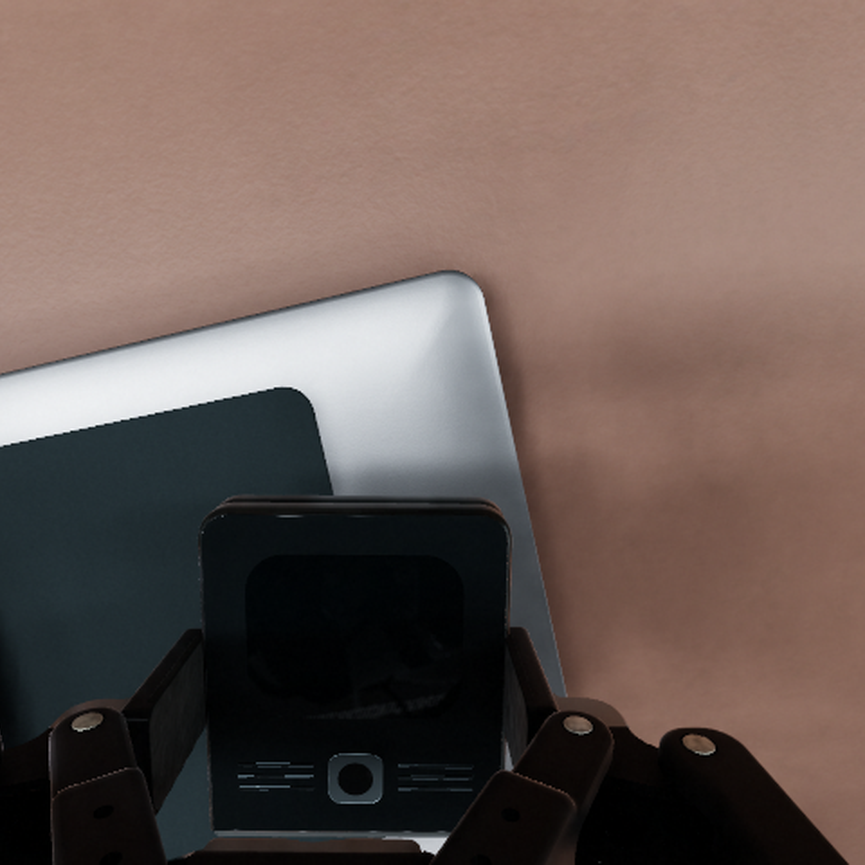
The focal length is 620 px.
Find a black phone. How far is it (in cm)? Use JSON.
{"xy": [366, 743], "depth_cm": 14.6}
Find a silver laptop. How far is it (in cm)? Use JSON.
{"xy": [415, 361], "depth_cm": 19.8}
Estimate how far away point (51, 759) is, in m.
0.099
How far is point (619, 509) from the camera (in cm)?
22.1
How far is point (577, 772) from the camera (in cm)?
9.5
